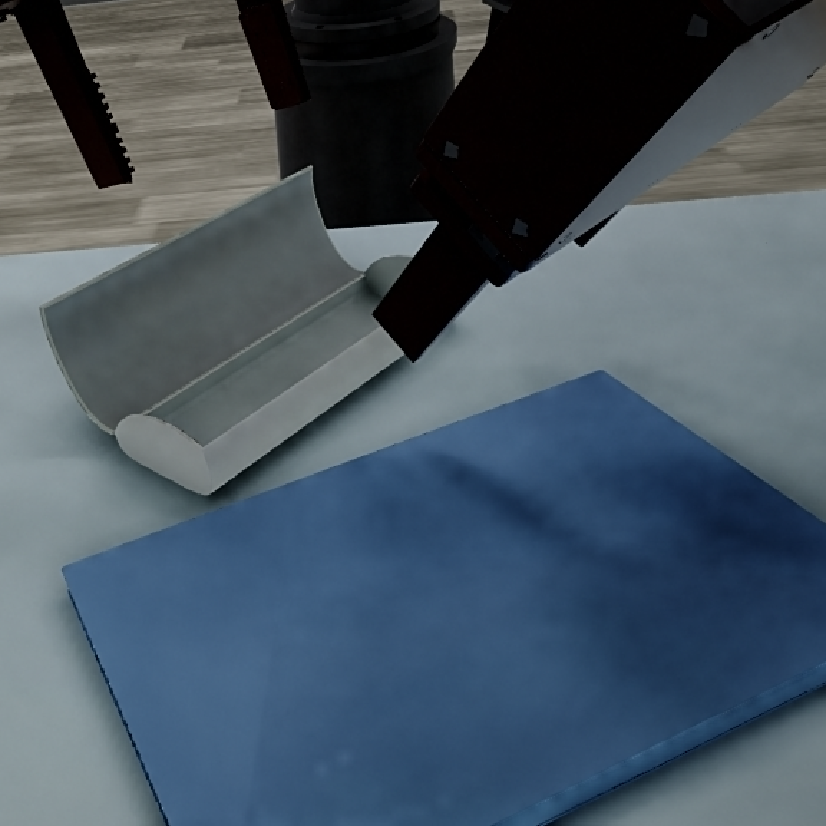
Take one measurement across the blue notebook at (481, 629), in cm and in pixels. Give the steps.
Actual span ~ 21.1 cm
Endpoints: (137, 756), (807, 510)
Apparent span = sqrt((807 - 137)**2 + (756 - 510)**2) = 714 px
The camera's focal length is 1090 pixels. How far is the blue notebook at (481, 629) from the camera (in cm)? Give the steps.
Depth = focal length * actual span / apparent span = 1090 * 21.1 / 714 = 32.2 cm
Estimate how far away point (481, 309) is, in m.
0.481
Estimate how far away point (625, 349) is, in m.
0.440
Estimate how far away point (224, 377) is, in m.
0.445
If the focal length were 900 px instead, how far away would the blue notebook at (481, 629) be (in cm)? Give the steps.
Depth = focal length * actual span / apparent span = 900 * 21.1 / 714 = 26.6 cm
